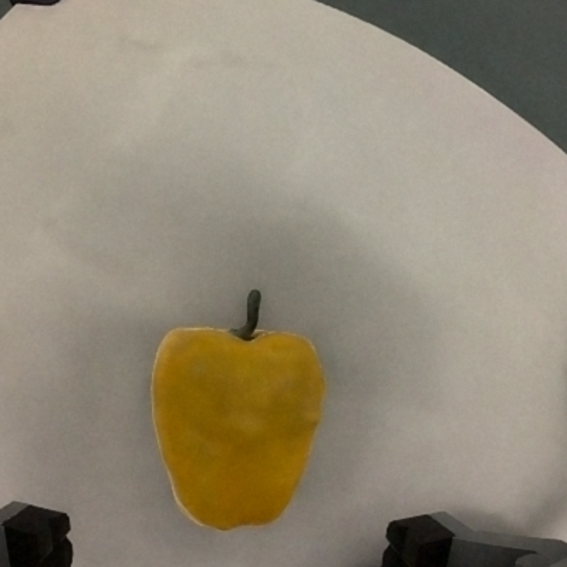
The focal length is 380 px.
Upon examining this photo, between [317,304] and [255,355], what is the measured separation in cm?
8.3

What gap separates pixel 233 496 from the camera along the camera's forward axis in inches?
5.12

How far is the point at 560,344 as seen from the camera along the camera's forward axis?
0.225m

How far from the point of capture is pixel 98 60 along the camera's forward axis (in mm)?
217

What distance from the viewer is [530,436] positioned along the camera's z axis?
210 mm

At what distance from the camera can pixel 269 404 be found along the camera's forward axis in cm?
12.4

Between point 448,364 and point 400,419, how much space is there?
4.5 cm

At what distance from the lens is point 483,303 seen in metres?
0.220

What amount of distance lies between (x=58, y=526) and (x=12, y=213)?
20.4 centimetres

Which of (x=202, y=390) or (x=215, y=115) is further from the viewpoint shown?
(x=215, y=115)

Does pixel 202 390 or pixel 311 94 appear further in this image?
pixel 311 94

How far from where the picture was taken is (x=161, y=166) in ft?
0.681

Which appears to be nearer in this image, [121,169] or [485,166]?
[121,169]

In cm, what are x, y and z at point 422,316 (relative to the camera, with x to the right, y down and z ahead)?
(8.3, 1.9, 21.2)

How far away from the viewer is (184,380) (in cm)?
12.3

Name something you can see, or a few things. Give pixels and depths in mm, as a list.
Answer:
- yellow bell pepper (252,401): 123 mm

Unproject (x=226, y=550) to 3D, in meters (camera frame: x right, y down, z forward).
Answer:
(-0.027, 0.152, 0.174)
